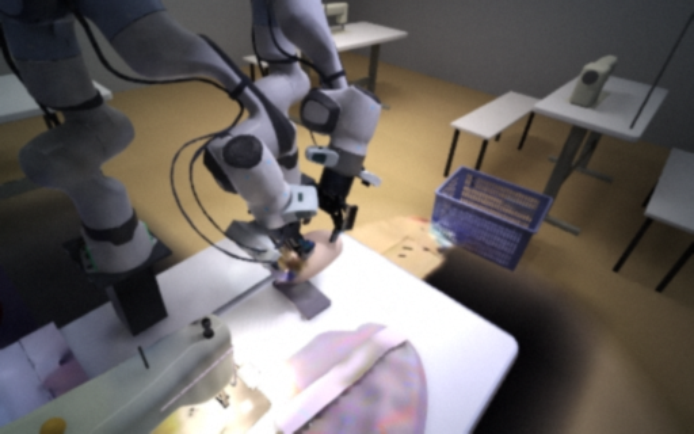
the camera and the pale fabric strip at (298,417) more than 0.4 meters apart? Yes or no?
Yes

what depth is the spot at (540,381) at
1.66 meters

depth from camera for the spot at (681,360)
1.80 meters

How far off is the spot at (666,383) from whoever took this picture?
1.70 meters

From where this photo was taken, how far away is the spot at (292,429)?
0.70 meters

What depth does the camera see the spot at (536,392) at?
1.62 meters

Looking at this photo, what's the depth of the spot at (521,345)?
1.81 meters

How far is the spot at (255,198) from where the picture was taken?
0.68 meters

